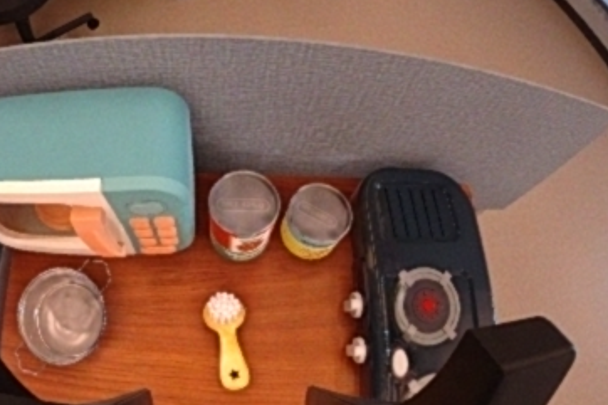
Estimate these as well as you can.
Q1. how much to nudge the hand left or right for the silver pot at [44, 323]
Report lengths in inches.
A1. 8.0 inches left

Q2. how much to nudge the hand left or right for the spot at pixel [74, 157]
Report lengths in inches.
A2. 4.7 inches left

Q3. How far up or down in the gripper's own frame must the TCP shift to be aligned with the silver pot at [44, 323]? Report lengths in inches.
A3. 4.8 inches down

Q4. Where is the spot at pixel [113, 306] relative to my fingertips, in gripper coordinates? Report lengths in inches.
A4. 4.9 inches left; 4.3 inches down; 8.3 inches forward

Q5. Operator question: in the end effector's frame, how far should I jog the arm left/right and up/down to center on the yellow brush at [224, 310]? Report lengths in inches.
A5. 0.2 inches left; 3.8 inches down

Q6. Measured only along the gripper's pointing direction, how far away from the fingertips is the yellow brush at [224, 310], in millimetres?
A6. 188 millimetres

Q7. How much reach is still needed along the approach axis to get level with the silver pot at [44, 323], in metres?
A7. 0.190 metres

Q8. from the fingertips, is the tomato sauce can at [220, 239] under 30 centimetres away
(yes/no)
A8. yes

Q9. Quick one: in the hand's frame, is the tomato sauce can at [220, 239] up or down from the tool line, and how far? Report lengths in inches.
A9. 1.5 inches down

